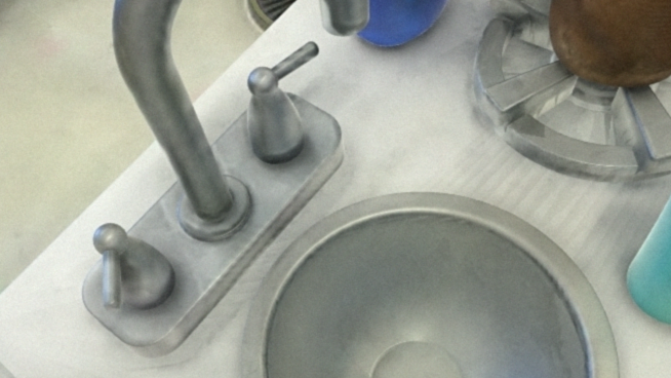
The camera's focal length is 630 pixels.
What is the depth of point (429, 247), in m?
0.33
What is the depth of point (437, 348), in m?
0.35
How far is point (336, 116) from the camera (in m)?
0.35
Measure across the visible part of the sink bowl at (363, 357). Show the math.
True size: about 16.3 cm
Edge pixels: (241, 373), (619, 373)
Size in pixels = 619 - 241 = 378 px
